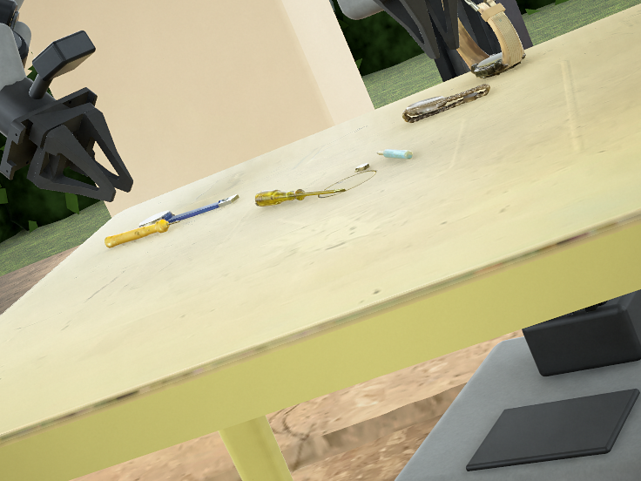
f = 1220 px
**Question:** depth from camera for the yellow screwdriver at 268,198
**Answer:** around 101.0 cm

**Question:** Can you tell me whether the blue strap watch at 169,213 or the spot at pixel 367,475 is closer to the camera?
**Answer:** the blue strap watch at 169,213

**Question:** The yellow screwdriver at 268,198 and the blue strap watch at 169,213: distance?
**Answer:** around 17.8 cm

**Question:** Say the depth of the brown watch at 422,109.
**Answer:** around 109.9 cm

**Question:** Depth of the spot at pixel 333,294 from the viewer?
**Answer:** around 68.7 cm

**Question:** How far off is the spot at pixel 579,92 from whoever took this picture?
**Answer:** around 93.1 cm

